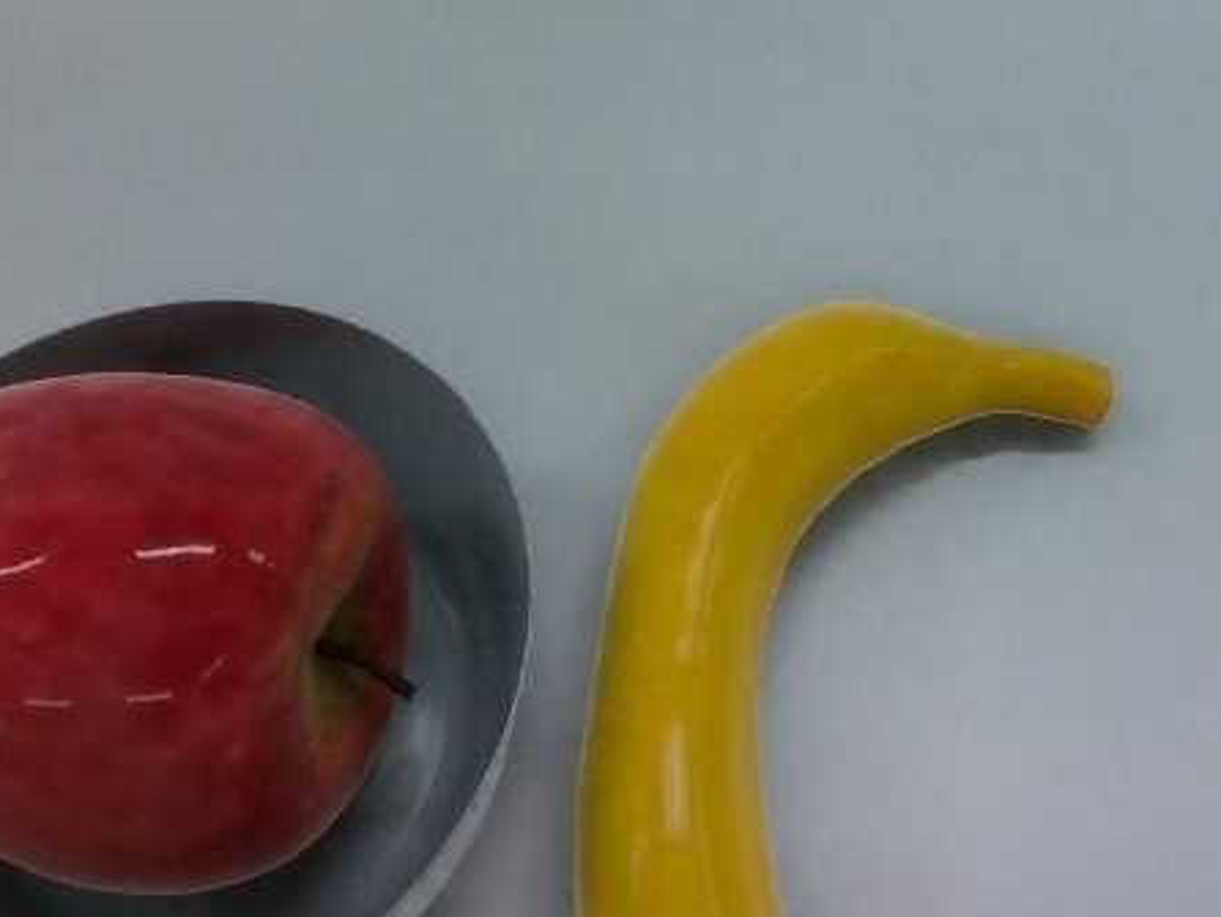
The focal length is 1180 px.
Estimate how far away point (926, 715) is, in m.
0.213
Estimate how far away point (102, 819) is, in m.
0.147
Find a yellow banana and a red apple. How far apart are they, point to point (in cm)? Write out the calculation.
Yellow banana: pixel (765, 420), depth ~ 20.7 cm
Red apple: pixel (86, 573), depth ~ 14.8 cm
Gap in the image plane ~ 9.5 cm
Depth gap = 20.7 - 14.8 = 5.9 cm
Distance = sqrt(gap in the image plane**2 + depth gap**2) = sqrt(9.5**2 + 5.9**2) = 11.2 cm
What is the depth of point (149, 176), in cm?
30.0
